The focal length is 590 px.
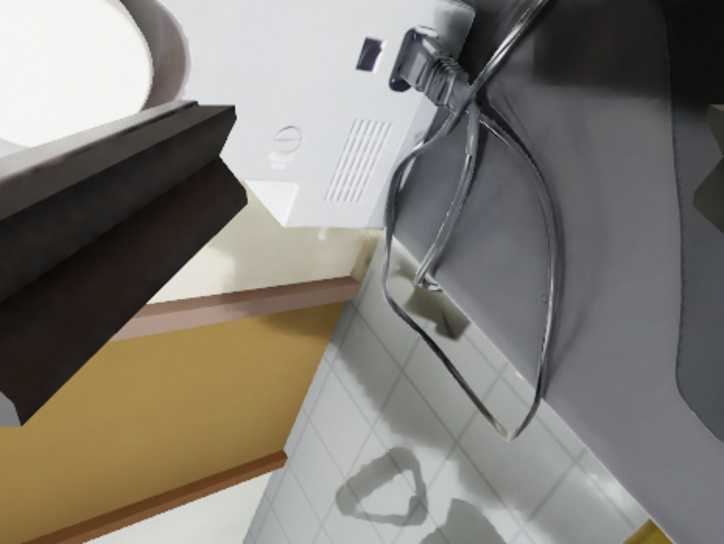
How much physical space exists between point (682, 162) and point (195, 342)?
1.499 m

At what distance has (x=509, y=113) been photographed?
0.338 metres

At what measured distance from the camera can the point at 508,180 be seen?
0.345m

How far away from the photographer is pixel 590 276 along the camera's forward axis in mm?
307

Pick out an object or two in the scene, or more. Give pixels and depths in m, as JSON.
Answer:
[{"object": "black power cord", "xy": [428, 70], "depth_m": 0.329}]

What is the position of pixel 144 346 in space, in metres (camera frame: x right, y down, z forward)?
(-0.520, 0.175, 1.537)

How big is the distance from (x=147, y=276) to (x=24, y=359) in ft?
0.075

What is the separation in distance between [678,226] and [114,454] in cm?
177.8

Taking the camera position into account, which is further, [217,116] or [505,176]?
[505,176]

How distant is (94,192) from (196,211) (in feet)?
0.101

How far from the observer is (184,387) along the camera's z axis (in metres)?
1.726

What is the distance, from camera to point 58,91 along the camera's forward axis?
0.246 m

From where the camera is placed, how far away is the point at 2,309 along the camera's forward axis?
6.7 centimetres

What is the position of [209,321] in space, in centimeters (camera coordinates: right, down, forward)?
(-37.2, 11.9, 155.2)

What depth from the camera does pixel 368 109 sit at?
35.8 cm

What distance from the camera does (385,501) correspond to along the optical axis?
71.33 inches

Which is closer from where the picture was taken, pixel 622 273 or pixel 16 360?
pixel 16 360

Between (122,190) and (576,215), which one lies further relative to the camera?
(576,215)
